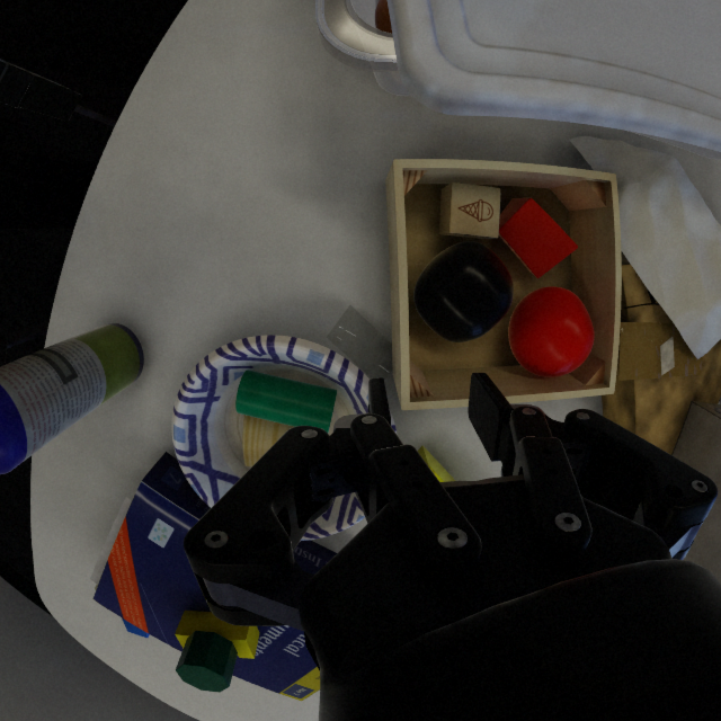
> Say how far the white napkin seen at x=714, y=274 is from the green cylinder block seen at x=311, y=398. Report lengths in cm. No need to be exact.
About 28 cm
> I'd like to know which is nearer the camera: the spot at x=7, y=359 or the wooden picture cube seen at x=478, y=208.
The wooden picture cube seen at x=478, y=208
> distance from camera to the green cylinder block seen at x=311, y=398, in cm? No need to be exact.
About 24 cm
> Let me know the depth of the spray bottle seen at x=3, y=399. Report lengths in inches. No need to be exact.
About 5 in
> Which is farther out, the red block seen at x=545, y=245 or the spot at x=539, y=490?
The red block seen at x=545, y=245
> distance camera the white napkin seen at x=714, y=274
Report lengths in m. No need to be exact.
About 0.18 m
